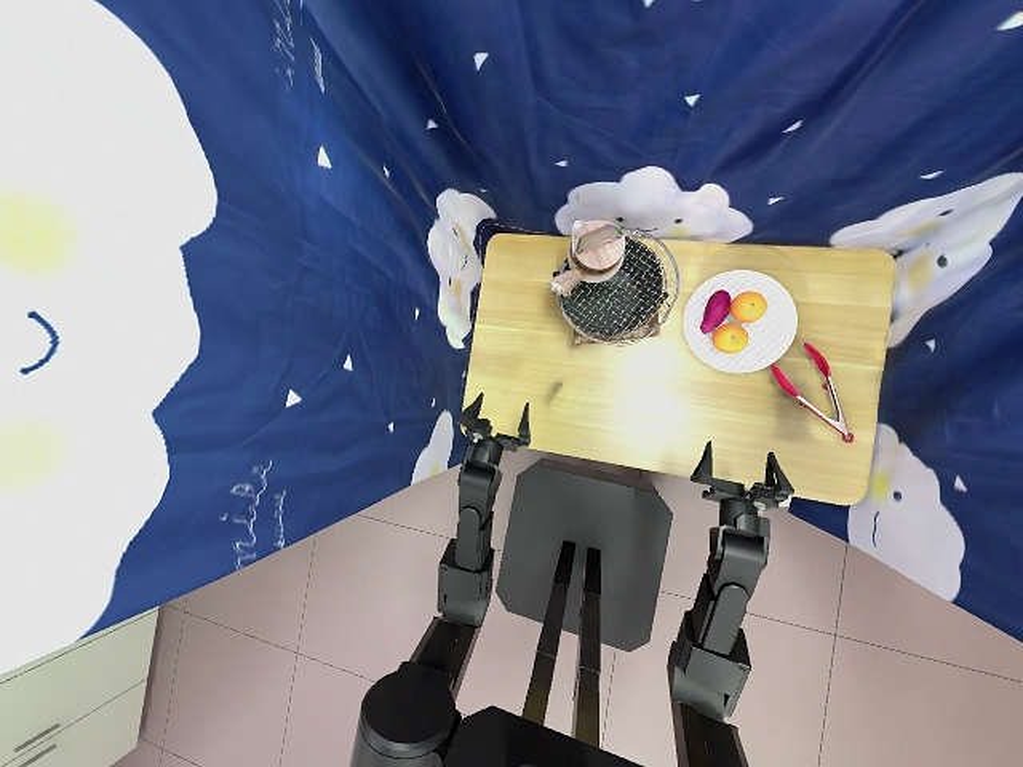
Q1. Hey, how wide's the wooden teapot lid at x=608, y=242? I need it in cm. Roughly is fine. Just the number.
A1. 10

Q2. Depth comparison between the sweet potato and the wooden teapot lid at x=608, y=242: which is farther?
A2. sweet potato

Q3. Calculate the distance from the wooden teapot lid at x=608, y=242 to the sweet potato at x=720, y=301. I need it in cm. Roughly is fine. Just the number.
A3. 36

